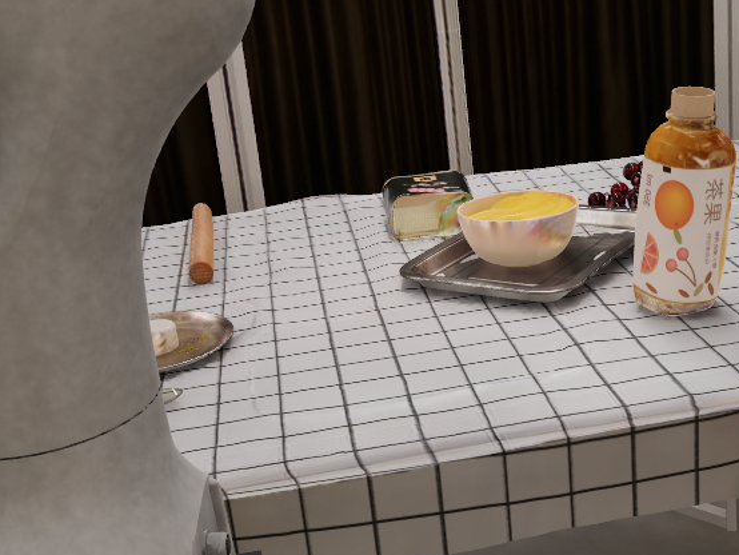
[request] Distance of the fruit drink bottle at (664, 282) relative to the brown wooden rolling pin at (203, 228)?
[reply] 21.6 inches
[request] Pixel (544, 270) and the brown wooden rolling pin at (203, 228): which one is nearer to the camera?
[reply] pixel (544, 270)
[request] Estimate how far from the lens the fruit drink bottle at (664, 282) is.
[reply] 35.9 inches
[request] Can you tell how far pixel (36, 304) is from the camera?
[reply] 18.5 inches
[request] From the camera, how far is the silver rectangular tray at (575, 254)?
[reply] 43.3 inches
[request] Guess how far pixel (383, 391) is from the lens.
[reply] 33.6 inches
[request] Distance of pixel (383, 391) relative to the silver rectangular tray at (575, 254)?
[reply] 13.0 inches
